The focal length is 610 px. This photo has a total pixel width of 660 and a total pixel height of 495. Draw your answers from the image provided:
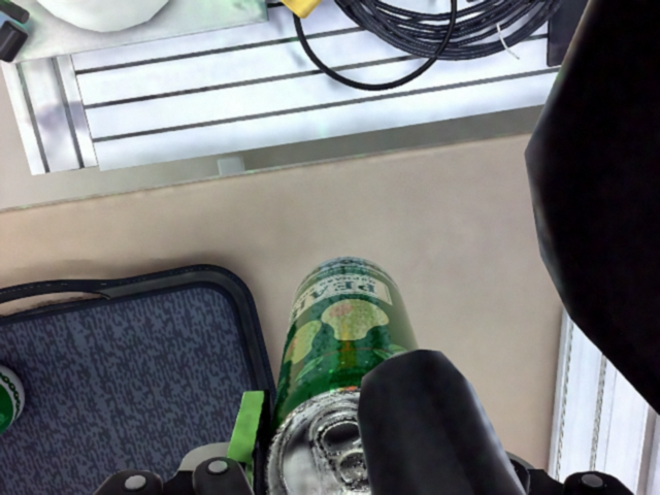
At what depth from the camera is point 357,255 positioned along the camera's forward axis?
16.67 inches

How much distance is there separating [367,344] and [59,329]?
321mm

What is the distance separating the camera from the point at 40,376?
0.442 metres

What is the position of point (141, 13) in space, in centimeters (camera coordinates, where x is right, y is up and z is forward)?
(-15.1, 18.7, 49.0)

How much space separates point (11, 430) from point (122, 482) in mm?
372

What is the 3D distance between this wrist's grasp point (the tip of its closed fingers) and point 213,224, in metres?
0.248

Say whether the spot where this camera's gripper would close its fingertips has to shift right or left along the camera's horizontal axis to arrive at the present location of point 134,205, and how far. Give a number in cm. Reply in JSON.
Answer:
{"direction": "left", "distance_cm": 14.1}

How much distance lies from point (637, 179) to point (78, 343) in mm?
456

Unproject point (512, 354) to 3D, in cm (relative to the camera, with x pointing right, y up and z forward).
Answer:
(13.2, -7.7, 44.2)

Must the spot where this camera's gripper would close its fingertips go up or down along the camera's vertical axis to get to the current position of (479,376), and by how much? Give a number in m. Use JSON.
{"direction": "down", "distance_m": 0.041}

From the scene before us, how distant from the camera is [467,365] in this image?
44.4cm

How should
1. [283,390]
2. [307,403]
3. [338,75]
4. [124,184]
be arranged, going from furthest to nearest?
1. [124,184]
2. [338,75]
3. [283,390]
4. [307,403]

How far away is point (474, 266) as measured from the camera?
1.396 ft

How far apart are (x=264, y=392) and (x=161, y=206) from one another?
25.6cm

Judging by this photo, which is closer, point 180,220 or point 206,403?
point 180,220

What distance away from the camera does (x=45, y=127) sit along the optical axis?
53.9 centimetres

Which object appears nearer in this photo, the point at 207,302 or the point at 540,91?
the point at 207,302

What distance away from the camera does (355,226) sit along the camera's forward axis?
16.47 inches

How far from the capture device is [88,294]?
430mm

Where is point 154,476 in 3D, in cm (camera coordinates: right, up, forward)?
(-4.1, -5.4, 14.3)

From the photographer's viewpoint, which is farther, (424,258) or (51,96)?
(51,96)

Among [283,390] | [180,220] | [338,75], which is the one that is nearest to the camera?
[283,390]

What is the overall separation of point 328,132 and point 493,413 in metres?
0.271

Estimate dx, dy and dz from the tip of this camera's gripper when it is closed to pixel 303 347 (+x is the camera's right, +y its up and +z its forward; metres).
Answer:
(-0.017, 0.021, 0.001)

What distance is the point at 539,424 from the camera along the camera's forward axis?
1.495 feet

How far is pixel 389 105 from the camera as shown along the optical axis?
0.537 meters

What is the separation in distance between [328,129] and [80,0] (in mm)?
218
